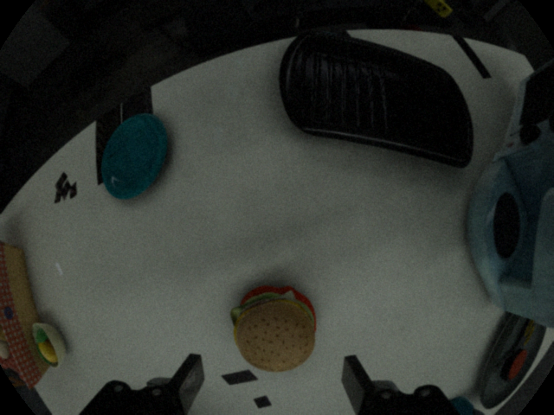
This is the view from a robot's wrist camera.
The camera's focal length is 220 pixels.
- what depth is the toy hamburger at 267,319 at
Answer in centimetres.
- The depth is 14.8 centimetres.
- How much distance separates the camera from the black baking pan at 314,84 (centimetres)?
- Somewhere near 22.4 centimetres.
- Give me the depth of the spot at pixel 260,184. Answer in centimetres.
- Somewhere near 21.6 centimetres.
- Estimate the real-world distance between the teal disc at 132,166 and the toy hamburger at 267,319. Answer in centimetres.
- About 21.9 centimetres, straight-line.
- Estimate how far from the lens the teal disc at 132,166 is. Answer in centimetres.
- 21.5 centimetres from the camera.
